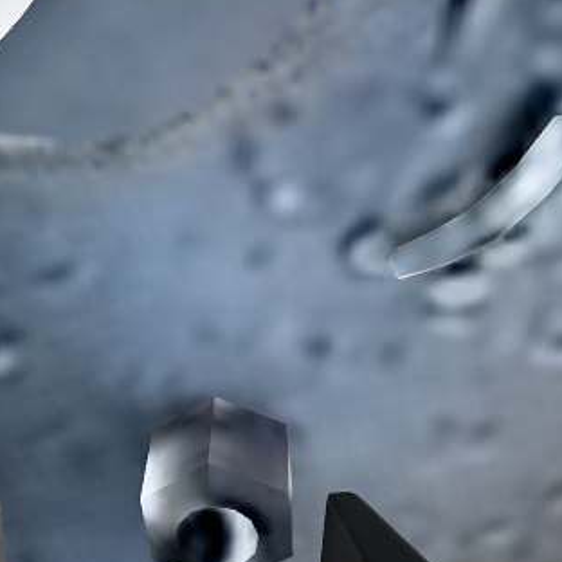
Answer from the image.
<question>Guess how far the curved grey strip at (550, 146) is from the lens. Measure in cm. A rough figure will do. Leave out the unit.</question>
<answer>9</answer>
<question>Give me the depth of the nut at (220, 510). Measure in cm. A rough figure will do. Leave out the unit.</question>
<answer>11</answer>
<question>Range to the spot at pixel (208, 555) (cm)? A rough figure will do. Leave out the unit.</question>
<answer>11</answer>
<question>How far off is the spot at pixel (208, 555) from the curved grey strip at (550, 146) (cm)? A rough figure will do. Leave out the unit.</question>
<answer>5</answer>
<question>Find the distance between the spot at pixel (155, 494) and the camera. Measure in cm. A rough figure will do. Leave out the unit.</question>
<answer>10</answer>
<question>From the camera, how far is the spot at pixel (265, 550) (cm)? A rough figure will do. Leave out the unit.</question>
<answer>10</answer>
